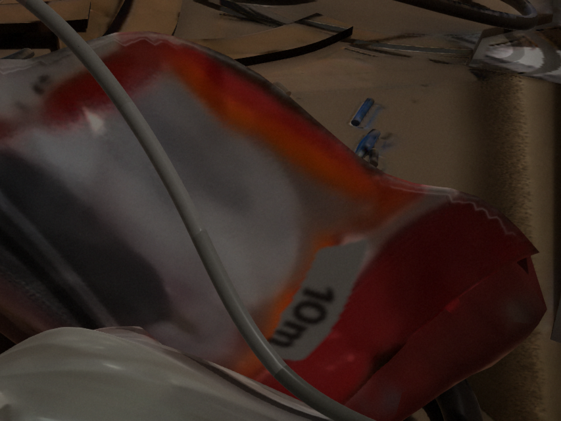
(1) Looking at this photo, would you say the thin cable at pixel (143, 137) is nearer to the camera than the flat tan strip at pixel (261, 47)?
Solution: yes
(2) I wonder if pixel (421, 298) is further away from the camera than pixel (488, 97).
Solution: no
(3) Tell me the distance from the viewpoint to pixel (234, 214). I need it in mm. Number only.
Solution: 603
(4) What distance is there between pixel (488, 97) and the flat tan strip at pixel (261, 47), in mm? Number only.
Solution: 66
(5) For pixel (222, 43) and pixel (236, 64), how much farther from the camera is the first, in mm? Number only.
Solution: 132
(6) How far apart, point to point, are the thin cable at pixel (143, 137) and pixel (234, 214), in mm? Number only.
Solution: 53
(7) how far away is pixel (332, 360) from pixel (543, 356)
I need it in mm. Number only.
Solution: 82
